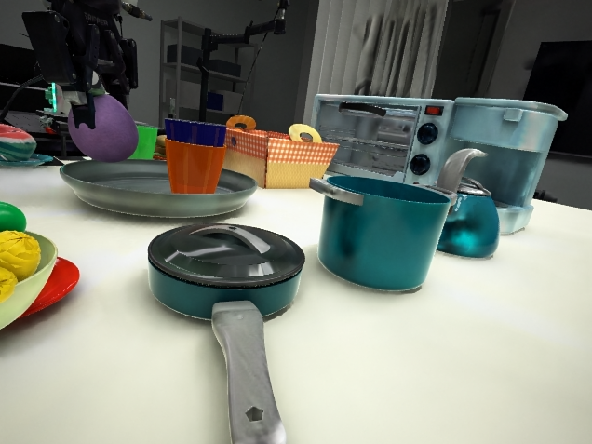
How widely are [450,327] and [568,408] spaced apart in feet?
0.251

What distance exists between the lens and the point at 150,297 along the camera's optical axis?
0.227 m

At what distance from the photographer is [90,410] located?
0.140 meters

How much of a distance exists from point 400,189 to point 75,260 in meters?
0.310

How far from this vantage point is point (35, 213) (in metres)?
0.350

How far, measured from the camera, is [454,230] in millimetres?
399

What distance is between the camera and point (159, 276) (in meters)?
0.207

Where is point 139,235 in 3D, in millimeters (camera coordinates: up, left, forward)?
(-14, 157, 330)

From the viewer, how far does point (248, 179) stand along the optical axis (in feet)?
1.738

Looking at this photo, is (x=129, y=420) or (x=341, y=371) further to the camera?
(x=341, y=371)

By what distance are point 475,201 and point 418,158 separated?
0.672ft

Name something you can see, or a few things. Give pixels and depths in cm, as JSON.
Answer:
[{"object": "pan lid", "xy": [258, 254], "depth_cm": 22.7}, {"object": "gray plate", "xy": [150, 178], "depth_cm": 55.3}, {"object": "teal pot", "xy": [373, 216], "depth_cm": 26.3}, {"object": "purple toy plum", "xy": [113, 140], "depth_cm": 36.6}, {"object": "orange cup", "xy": [181, 162], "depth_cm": 40.8}, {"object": "blue cup", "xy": [194, 130], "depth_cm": 39.6}]

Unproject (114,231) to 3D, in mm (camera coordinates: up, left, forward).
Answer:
(-9, 183, 332)

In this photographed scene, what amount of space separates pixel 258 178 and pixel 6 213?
49.2 cm

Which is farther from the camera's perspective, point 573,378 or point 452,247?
point 452,247

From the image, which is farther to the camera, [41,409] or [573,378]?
[573,378]

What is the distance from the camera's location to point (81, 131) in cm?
35.4

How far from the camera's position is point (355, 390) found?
0.560 feet
